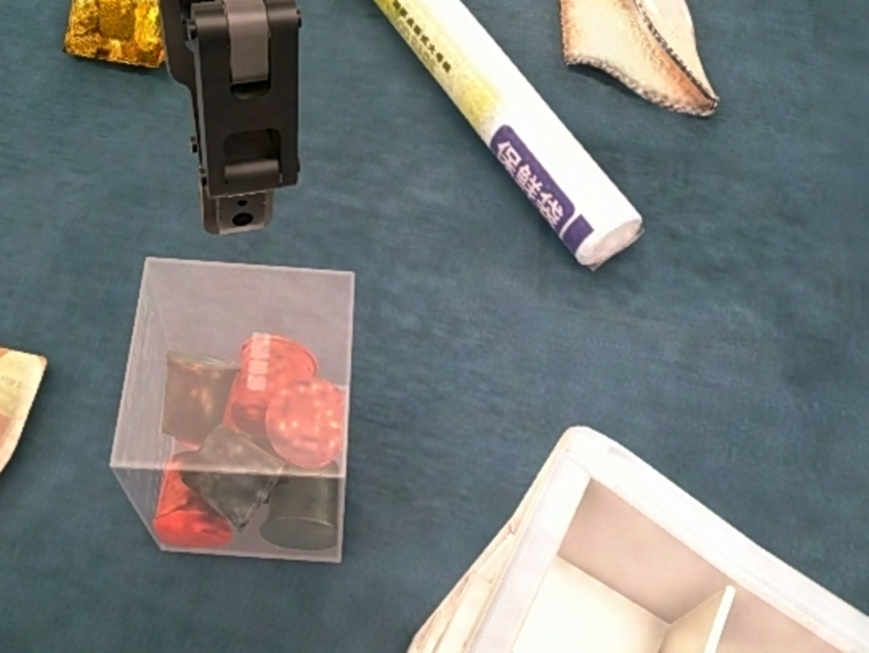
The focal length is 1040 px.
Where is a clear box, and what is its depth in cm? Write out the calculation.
Position in the image: (266, 342)
Opposite edges: (120, 401), (347, 417)
Span in the image = √((347 - 120)² + (417 - 401)²) = 228 px
Real span ≈ 7.9 cm
Depth = focal length × real span / span in the image = 1040 × 7.9 / 228 = 36.0 cm
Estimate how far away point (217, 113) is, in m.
0.259
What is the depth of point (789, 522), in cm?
47.7
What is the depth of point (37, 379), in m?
0.467
